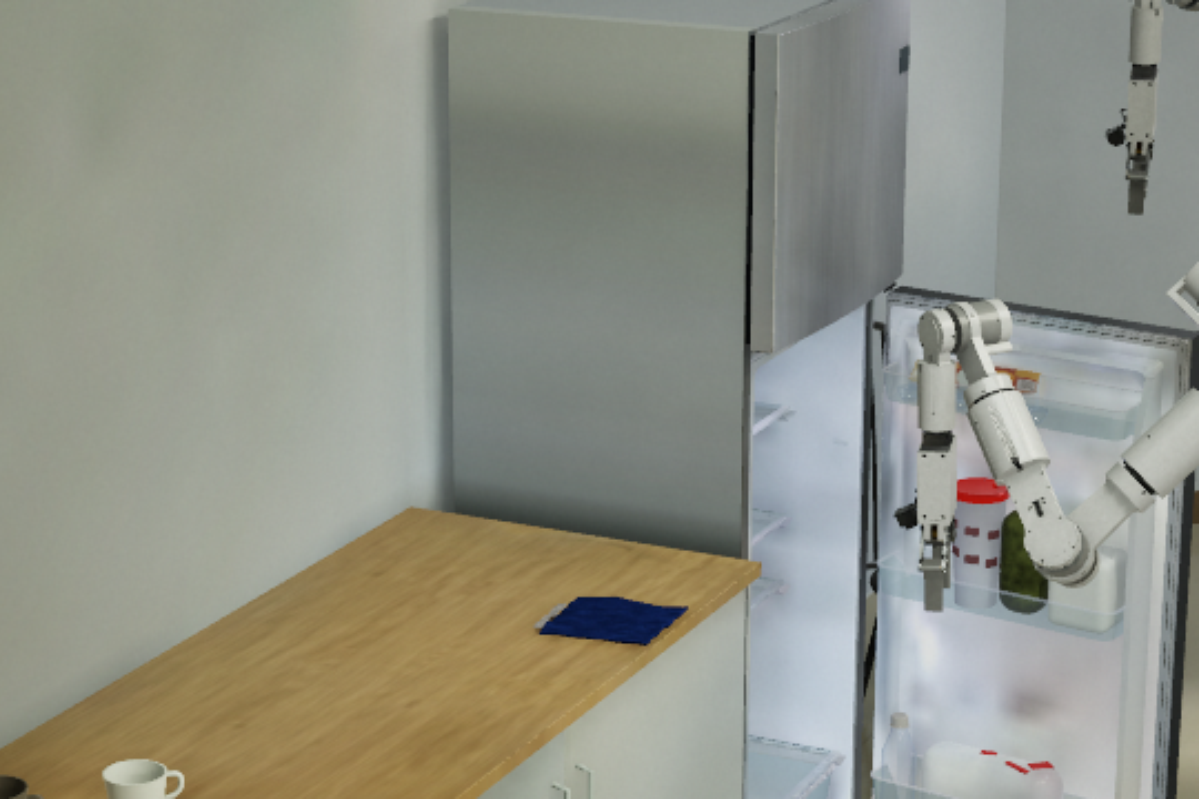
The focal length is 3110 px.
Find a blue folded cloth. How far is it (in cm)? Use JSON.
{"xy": [591, 620], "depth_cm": 448.2}
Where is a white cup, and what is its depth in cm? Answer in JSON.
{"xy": [145, 780], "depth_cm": 388.9}
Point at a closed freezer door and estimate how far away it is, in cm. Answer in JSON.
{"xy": [838, 89], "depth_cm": 477.0}
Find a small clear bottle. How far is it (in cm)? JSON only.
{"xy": [907, 755], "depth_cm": 525.0}
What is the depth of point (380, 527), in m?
4.913
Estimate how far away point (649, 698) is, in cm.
447.6
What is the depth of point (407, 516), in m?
4.965
